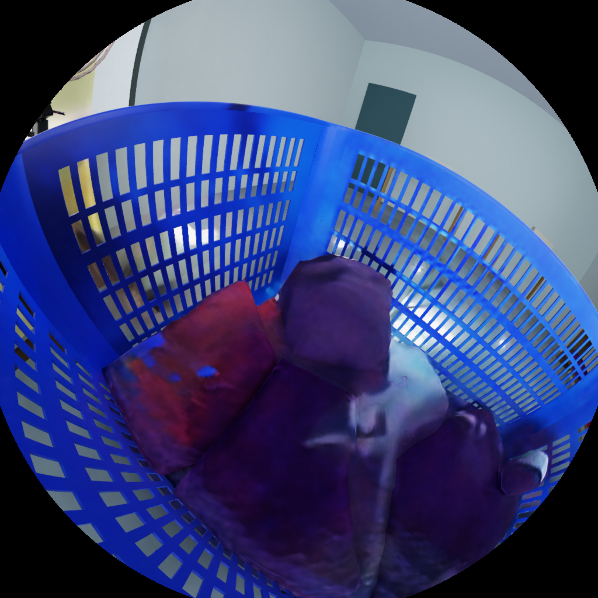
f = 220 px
Input: Which has the larger distance to the camera, point 152,191 or point 225,393?
Output: Point 225,393 is more distant.
Input: Between the blue plastic crate at 92,340 and point 226,165, what's the distance?
Output: approx 24.9 centimeters
Input: Can you tell how much farther the camera is from point 237,209 than from point 226,165?
Output: Roughly 5.4 centimeters.
Input: From where this photo was taken, how far away is the blue plastic crate at 92,340?
Output: Estimated at 16.9 centimeters.
Input: How far is it from point 237,209 over to point 136,214?
Output: I get 12.4 centimeters.
Input: Give me the depth of point 117,323.
Output: Roughly 19.6 centimeters.
Input: Depth of point 136,214 from the viewer?
Output: Depth: 15.0 centimeters.
